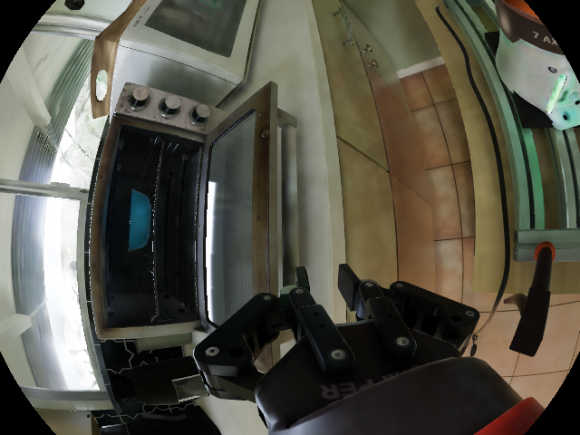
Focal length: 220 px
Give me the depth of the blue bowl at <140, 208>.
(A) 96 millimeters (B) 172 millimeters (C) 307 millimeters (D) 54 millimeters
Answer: C
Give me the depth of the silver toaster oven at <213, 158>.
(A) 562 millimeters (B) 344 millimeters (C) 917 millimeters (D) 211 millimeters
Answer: B
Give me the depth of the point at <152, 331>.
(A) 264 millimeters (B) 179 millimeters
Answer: A
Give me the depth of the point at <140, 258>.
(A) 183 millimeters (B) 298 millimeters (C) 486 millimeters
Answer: C
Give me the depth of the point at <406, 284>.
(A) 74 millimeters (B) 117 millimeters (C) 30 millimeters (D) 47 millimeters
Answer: B
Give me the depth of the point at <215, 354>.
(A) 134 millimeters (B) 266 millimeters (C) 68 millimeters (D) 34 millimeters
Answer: C
